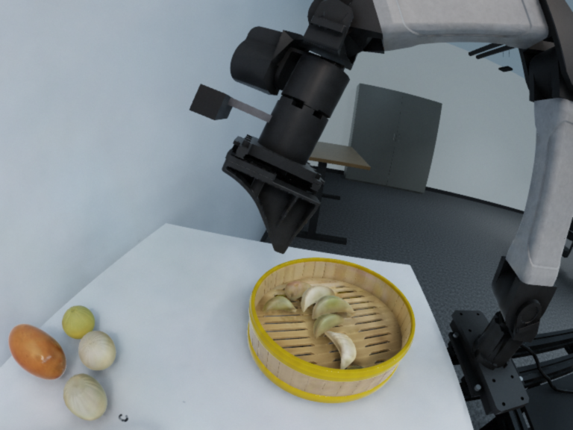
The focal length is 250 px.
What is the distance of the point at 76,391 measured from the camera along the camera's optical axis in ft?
0.462

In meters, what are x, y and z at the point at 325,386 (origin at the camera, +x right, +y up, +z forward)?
(0.040, -0.175, 0.217)

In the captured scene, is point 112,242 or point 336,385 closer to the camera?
point 336,385

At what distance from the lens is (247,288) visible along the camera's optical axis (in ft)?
1.348

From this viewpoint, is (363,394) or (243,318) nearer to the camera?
(363,394)

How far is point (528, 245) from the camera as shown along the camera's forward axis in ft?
0.601

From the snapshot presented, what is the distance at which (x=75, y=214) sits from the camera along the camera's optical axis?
0.307 m

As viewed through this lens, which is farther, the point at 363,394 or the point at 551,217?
the point at 363,394

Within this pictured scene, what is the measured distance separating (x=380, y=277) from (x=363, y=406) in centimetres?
19.7

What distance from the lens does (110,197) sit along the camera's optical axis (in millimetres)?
389

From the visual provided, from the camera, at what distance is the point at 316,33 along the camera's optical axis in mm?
185

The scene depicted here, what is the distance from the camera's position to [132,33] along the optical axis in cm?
32.0

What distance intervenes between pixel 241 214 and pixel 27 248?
1.105m

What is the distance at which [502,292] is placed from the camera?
218 millimetres

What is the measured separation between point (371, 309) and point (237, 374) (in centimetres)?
21.4

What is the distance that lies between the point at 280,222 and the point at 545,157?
0.298 m

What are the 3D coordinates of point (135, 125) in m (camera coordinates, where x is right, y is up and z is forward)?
(-0.297, 0.175, 0.417)
